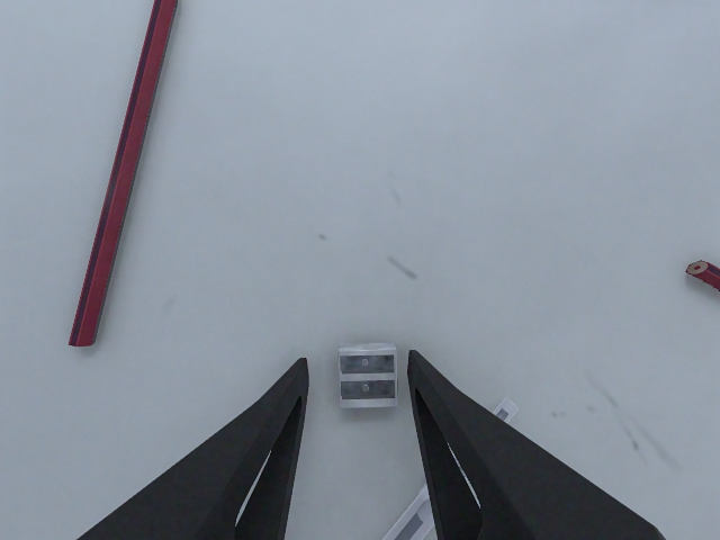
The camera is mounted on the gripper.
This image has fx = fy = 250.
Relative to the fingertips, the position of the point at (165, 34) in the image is higher.
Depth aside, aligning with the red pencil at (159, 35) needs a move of 9.6 cm left and 13.8 cm up.
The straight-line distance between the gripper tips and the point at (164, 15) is 19.3 cm.
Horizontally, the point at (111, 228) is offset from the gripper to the left.
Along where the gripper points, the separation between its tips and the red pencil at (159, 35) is 7.6 cm.
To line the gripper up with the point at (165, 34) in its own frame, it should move 9.5 cm left and 13.9 cm up.
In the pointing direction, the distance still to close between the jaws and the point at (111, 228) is 3.2 cm.
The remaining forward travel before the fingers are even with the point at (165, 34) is 7.9 cm.
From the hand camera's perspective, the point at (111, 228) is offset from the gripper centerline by 5.3 cm up.
